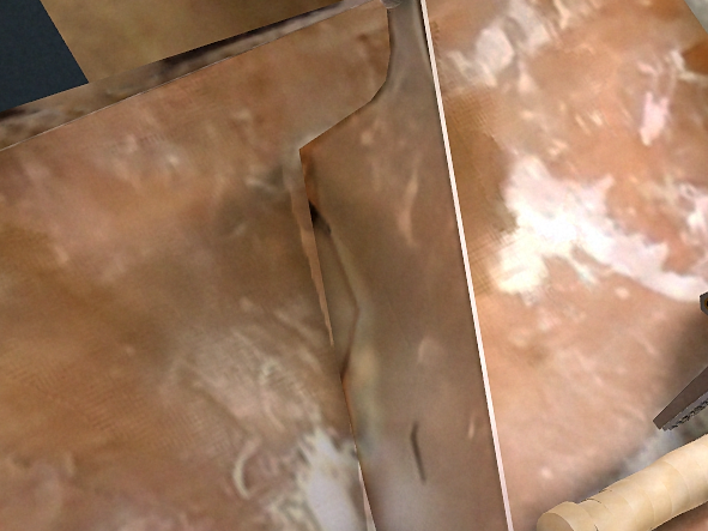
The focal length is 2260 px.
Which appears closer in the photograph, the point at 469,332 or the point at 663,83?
the point at 469,332

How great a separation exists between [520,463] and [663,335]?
110 mm

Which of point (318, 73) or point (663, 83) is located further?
point (663, 83)

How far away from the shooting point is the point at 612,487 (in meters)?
0.948

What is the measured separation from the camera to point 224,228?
3.080 feet

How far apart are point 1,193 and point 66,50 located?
0.696 m

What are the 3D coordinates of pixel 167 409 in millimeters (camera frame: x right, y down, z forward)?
(-74, 57, 887)

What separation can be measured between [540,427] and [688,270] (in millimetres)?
128

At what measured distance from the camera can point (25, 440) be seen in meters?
0.854

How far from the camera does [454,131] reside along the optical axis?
1020mm

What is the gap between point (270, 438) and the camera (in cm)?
90.3

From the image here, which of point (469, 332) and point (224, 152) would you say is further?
point (224, 152)

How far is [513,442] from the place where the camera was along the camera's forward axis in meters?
0.956

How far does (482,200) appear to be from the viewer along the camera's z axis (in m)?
1.009

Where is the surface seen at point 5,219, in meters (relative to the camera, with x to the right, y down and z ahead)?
(-0.138, -0.018, 0.893)

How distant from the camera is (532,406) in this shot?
0.969 m

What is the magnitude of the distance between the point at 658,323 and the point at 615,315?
2.3 cm

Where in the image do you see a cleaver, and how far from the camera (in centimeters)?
(434, 381), 87.5 centimeters
